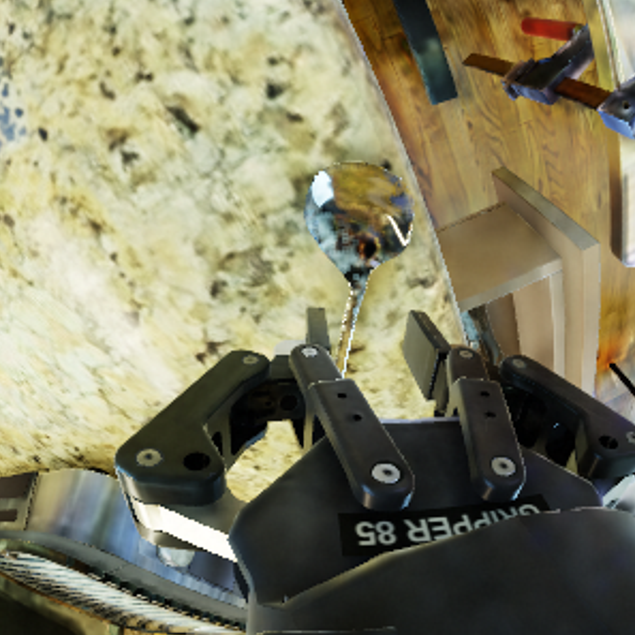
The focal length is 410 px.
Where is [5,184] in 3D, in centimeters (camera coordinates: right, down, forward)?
(-14.6, -5.8, 14.6)

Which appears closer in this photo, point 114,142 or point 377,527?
point 377,527

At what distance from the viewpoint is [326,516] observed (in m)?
0.072

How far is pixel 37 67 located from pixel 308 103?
0.376 feet

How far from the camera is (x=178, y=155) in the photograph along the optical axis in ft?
0.484

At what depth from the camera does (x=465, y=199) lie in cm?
112.4

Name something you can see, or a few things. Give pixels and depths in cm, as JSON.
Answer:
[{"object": "steel spoon", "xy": [364, 217], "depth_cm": 16.8}]

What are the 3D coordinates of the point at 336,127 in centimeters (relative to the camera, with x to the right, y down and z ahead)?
(0.8, -7.2, 14.5)

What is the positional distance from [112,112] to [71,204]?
4.8 centimetres

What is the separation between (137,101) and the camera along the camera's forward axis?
5.21 inches

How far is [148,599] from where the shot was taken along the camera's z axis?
261 millimetres

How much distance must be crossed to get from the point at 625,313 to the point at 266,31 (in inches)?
75.50

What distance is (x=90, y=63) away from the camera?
120 millimetres

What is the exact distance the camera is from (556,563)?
3.4 centimetres

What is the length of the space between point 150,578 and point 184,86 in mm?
323

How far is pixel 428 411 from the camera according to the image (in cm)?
25.3

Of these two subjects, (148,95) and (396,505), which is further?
(148,95)

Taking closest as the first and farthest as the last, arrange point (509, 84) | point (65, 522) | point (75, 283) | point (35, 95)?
point (35, 95) → point (75, 283) → point (65, 522) → point (509, 84)
